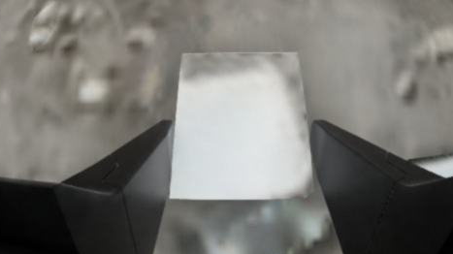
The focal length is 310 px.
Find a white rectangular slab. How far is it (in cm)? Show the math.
Pixel: (246, 110)
Endpoints: (174, 126), (307, 126)
Size in pixels = 307 - 174 = 133 px
True size: about 4.8 cm
Depth = focal length * true size / size in pixels = 310 * 4.8 / 133 = 11.2 cm
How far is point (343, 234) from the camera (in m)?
0.082
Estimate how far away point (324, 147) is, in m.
0.096
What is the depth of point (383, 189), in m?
0.064
